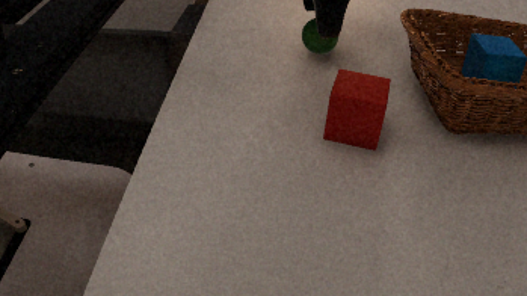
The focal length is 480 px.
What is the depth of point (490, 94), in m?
0.382
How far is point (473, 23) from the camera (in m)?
0.535
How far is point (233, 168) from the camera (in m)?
0.393
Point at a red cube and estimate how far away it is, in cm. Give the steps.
Pixel: (345, 120)
Edges: (349, 144), (363, 74)
Apparent span = √((363 − 349)² + (144 − 74)²) = 71 px
Actual span ≈ 6.5 cm
Depth = focal length × actual span / apparent span = 480 × 6.5 / 71 = 43.9 cm
